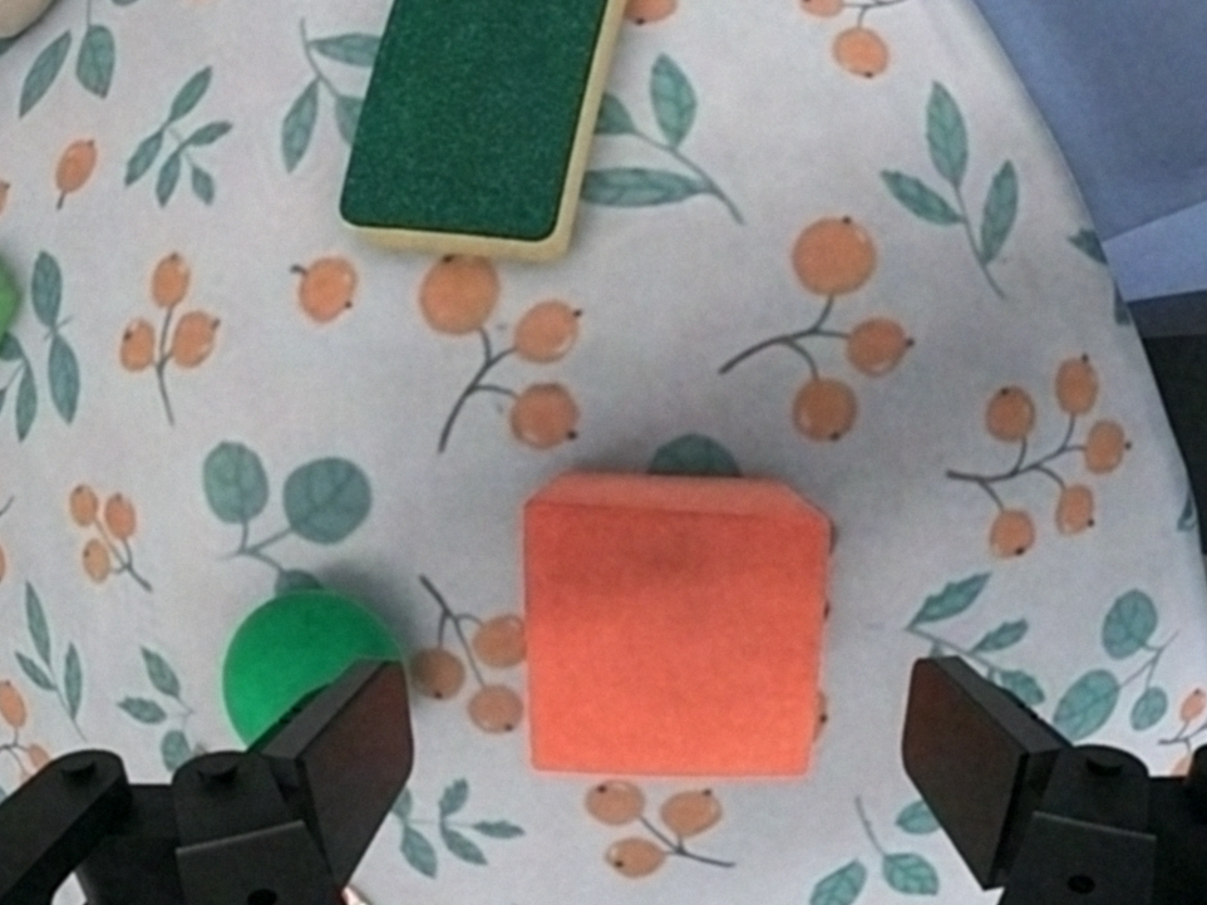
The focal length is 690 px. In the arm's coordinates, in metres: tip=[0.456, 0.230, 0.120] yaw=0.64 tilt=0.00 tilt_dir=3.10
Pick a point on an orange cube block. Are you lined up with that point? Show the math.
Orange cube block: at (655, 673)
Spot straight below the gripper: (655, 624)
Gap right in the image ≈ 0.000 m
Gap up in the image ≈ -0.013 m
Image right, in the arm's axes = (cos(yaw), sin(yaw)) = (cos(0.64), sin(0.64)) = (0.802, 0.597)
Image up, in the arm's axes = (-sin(yaw), cos(yaw)) = (-0.597, 0.802)
Move = gap right × image right + gap up × image up = 0.000 × (0.802, 0.597) + (-0.013) × (-0.597, 0.802) = (0.008, -0.010) m
Target = tip + move = (0.456, 0.230) + (0.008, -0.010) = (0.464, 0.220) m
Distance to move = √(0.008² + (-0.010)²) = 0.013 m
Lined up (within 0.02 m)? 0.013 < 0.02, so yes
